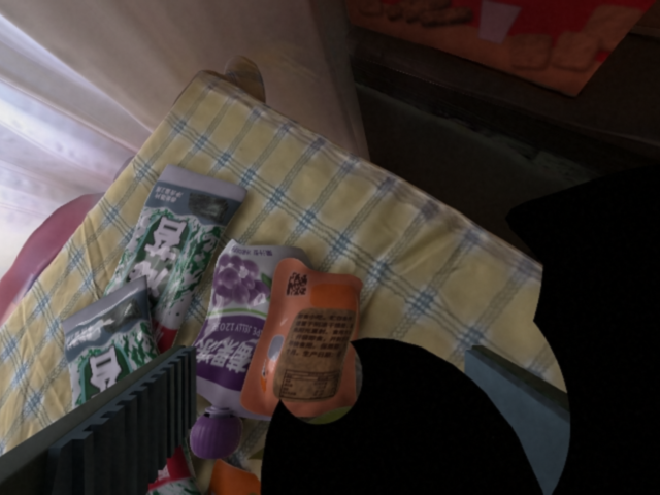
Of the two, the green seaweed packet at (186,212) and the point at (182,364), the farther is the green seaweed packet at (186,212).
Comparing the point at (139,102) and the point at (622,263), the more distant object is the point at (139,102).
Seen from the camera, the point at (220,270) lies at a depth of 17.8cm.
The segment joining the point at (41,138) and the green seaweed packet at (186,212) has a length of 27.9cm.
The point at (183,15) has a depth from the camera of 27.4cm.
